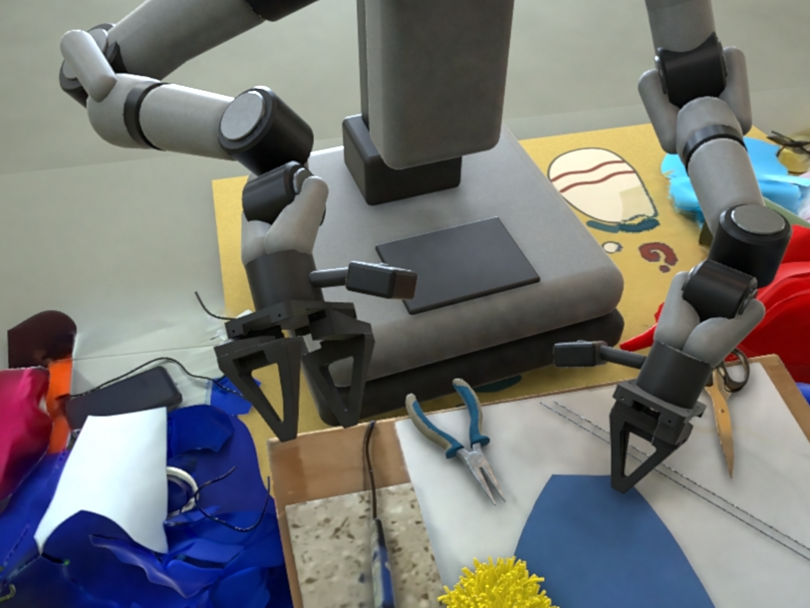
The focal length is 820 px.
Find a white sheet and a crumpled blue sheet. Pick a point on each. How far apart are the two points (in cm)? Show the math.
White sheet: pixel (129, 486), depth ≈ 108.0 cm
Crumpled blue sheet: pixel (190, 433), depth ≈ 116.5 cm
Gap in the image plane ≈ 8.7 cm
Depth gap = 116.5 − 108.0 = 8.5 cm
Distance = √(gap in the image plane² + depth gap²) = √(8.7² + 8.5²) = 12.2 cm
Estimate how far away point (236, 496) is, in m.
1.127
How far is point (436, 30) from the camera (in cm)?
95.8
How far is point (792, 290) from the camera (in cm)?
111.8
